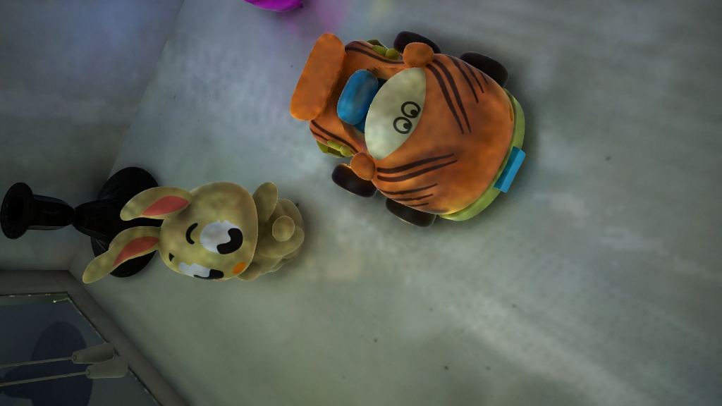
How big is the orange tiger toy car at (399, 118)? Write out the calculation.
True size ~ 12.6 cm
Opposite edges: (300, 76), (518, 169)
Size in pixels = sqrt((518 - 300)**2 + (169 - 76)**2) = 237 px
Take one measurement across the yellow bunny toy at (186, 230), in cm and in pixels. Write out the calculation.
True size ~ 11.0 cm
Opposite edges: (119, 232), (304, 229)
Size in pixels = sqrt((304 - 119)**2 + (232 - 229)**2) = 185 px
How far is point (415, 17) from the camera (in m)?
0.32
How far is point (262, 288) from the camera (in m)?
0.36
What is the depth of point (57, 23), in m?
0.38
